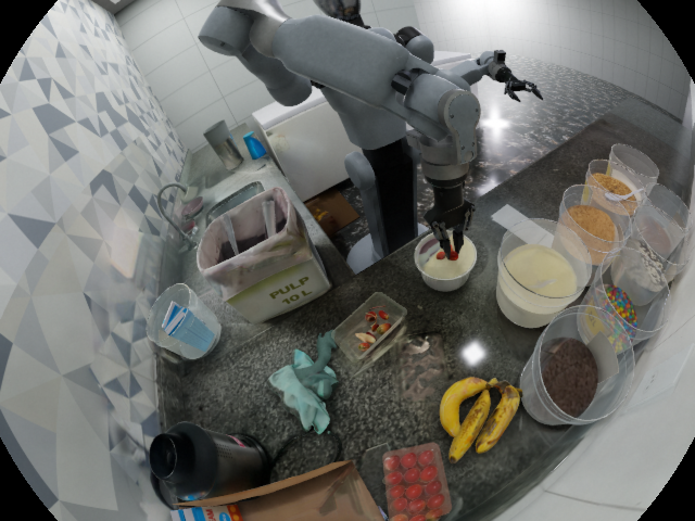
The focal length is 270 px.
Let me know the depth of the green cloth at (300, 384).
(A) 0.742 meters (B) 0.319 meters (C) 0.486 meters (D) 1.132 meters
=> C
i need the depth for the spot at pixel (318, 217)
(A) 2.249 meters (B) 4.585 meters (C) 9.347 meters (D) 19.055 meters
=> A
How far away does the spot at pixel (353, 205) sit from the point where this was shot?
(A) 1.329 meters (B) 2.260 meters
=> B
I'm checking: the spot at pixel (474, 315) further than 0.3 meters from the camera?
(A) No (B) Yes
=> B
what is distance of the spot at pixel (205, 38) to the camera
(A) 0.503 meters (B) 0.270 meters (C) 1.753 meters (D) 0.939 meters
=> B
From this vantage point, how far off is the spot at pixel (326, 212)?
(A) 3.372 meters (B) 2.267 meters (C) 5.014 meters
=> B
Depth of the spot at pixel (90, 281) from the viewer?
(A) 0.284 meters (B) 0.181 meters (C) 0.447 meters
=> C
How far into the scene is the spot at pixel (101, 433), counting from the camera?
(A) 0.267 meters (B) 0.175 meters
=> A
